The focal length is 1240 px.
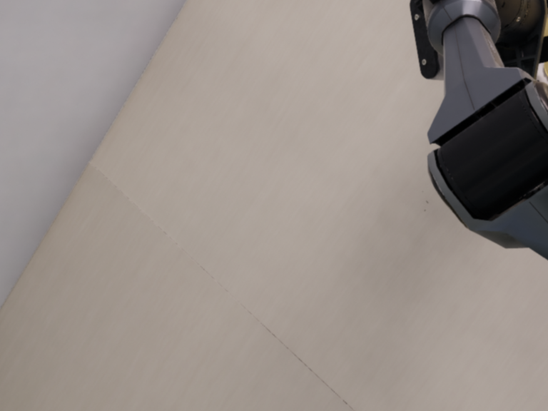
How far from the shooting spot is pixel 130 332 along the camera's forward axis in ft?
4.977

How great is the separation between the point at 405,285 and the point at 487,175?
52.4cm

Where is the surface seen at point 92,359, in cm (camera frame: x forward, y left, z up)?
(154.5, 22.5, -19.1)

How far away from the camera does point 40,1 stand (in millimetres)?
1331

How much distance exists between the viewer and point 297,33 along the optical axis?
1424 mm

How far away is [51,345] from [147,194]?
237 millimetres

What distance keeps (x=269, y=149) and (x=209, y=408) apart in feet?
1.015

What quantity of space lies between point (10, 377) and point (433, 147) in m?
0.651

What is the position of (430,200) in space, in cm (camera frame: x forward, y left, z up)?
(132.6, -16.8, 0.6)

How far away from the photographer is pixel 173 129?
150.7 cm

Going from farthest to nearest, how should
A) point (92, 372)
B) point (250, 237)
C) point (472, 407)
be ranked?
1. point (92, 372)
2. point (250, 237)
3. point (472, 407)

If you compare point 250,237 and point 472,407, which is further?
point 250,237

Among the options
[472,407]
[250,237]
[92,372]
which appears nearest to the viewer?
[472,407]

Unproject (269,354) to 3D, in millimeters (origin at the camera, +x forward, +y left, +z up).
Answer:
(1414, 5, -169)

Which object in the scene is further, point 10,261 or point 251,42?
point 10,261

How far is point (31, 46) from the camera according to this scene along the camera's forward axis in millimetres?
1363

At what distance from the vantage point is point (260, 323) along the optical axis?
1.424m

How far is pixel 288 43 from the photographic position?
143.0 cm

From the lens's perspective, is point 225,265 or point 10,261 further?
point 10,261

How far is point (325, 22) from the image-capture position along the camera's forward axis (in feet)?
4.613

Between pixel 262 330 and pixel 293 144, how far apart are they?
216 millimetres

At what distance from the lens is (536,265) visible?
49.64 inches

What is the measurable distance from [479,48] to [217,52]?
2.065 ft
